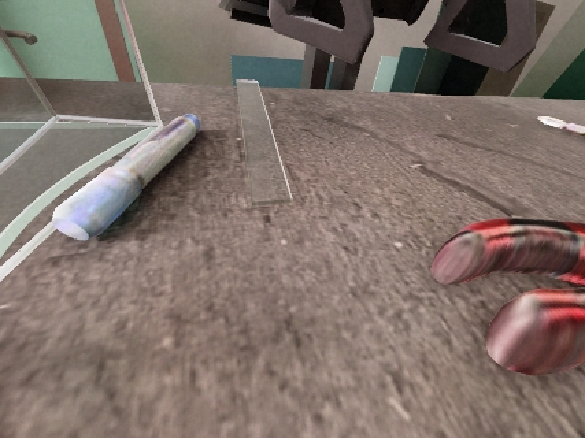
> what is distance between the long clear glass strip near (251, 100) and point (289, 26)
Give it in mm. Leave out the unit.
116
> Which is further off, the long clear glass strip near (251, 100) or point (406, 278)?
long clear glass strip near (251, 100)
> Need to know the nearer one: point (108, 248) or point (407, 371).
point (407, 371)
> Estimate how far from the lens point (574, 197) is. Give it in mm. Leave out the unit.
183
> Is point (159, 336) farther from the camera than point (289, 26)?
no
